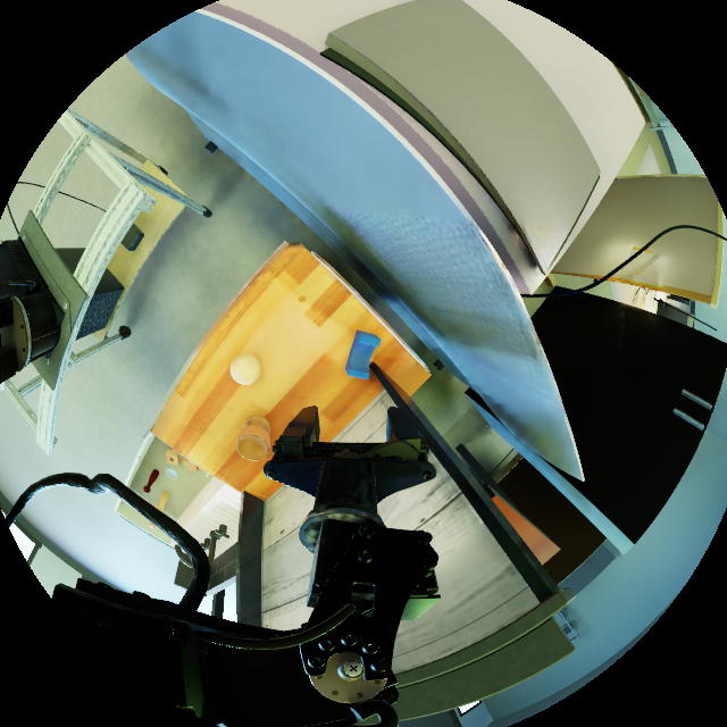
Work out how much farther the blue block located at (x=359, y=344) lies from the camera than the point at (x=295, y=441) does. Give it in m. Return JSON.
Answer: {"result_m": 0.213}
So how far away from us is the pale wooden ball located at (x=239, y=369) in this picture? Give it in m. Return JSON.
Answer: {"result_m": 0.317}
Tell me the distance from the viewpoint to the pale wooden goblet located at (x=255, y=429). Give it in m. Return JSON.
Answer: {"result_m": 0.344}
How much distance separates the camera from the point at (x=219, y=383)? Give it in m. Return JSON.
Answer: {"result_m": 0.356}
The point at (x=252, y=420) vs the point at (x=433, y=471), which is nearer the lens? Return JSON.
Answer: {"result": "point at (x=433, y=471)"}
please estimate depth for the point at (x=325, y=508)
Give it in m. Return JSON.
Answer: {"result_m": 0.100}
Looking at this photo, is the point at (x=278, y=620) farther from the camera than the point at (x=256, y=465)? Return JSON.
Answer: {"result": false}
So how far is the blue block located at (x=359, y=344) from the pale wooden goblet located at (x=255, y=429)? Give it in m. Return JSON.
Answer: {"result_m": 0.188}
